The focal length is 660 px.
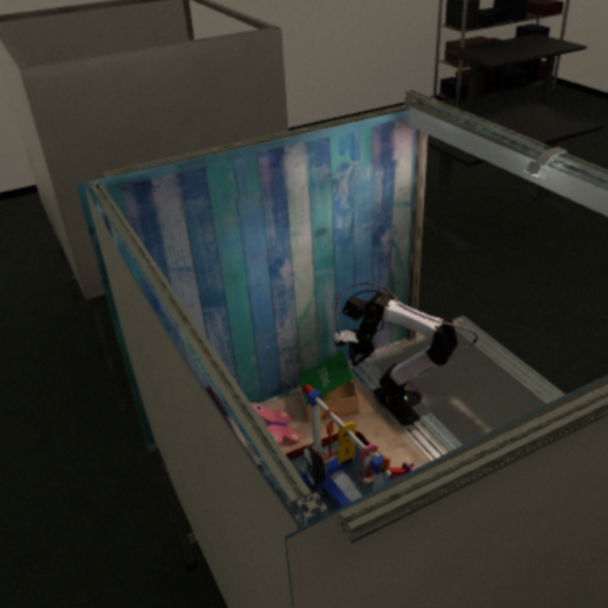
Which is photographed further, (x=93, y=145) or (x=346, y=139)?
(x=93, y=145)

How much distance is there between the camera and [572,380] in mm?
3501

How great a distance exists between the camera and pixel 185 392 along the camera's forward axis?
1.194 m

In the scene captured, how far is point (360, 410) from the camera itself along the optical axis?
2317mm

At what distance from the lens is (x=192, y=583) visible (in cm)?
263.7

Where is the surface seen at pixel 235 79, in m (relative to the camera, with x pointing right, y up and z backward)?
(-0.298, 0.984, -2.896)

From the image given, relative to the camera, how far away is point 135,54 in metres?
2.657

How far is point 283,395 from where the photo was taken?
2.434 m

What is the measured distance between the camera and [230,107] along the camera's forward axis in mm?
2948

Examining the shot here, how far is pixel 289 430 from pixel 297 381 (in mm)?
289

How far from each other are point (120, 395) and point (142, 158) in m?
1.269

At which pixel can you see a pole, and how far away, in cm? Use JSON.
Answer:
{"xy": [316, 414], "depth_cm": 188.6}

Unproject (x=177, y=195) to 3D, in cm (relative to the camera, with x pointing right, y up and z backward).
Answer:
(-36.0, 31.0, -188.8)

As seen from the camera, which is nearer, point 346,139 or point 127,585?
point 346,139

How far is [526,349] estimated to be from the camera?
3.737 metres

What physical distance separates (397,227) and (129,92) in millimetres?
1265

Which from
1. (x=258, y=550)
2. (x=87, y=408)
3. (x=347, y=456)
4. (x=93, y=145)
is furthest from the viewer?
(x=87, y=408)

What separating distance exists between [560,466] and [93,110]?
2.300 meters
